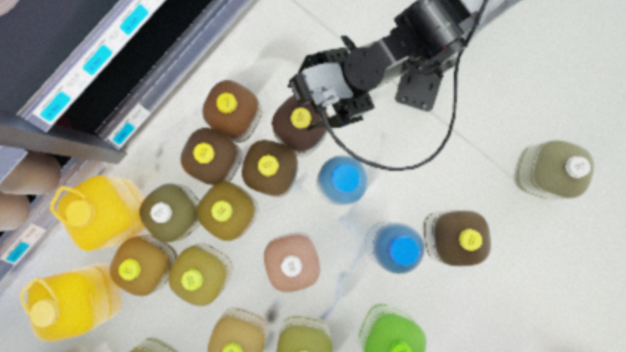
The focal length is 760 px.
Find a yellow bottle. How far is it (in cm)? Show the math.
Pixel: (89, 293)
Edge pixels: (64, 271), (80, 335)
Size in pixels = sqrt((80 - 64)^2 + (335 - 271)^2) = 66 px
Physical size ≈ 9.9 cm
Depth = focal length * physical size / size in pixels = 760 * 9.9 / 66 = 114.0 cm
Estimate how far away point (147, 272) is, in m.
1.235
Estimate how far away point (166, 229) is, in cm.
124.4
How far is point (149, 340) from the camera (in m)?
1.329
